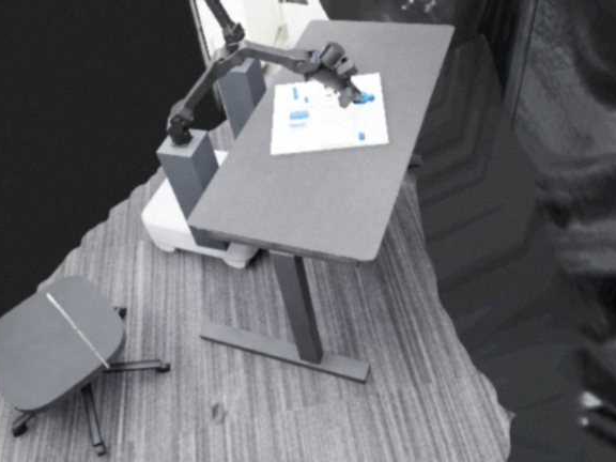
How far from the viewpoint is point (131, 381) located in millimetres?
2226

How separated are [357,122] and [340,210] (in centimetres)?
39.5

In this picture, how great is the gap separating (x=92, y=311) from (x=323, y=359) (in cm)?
88.0

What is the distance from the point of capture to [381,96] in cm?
198.5

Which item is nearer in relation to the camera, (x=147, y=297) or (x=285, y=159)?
(x=285, y=159)

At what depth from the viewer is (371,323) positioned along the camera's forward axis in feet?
7.428

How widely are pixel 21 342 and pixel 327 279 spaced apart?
1.218m

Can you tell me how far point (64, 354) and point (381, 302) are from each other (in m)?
1.222

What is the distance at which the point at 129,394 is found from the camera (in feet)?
7.183

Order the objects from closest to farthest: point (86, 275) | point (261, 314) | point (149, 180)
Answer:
point (261, 314) < point (86, 275) < point (149, 180)

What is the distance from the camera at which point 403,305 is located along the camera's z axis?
2301 mm

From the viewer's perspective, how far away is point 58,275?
2.646 m

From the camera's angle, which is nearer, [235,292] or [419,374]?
[419,374]

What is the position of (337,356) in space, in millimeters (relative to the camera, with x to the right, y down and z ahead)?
(111, 476, 2148)

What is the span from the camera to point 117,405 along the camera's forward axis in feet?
7.096

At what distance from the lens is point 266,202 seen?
172.9 centimetres

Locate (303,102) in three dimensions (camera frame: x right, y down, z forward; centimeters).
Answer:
(-1.7, -45.9, 201.2)
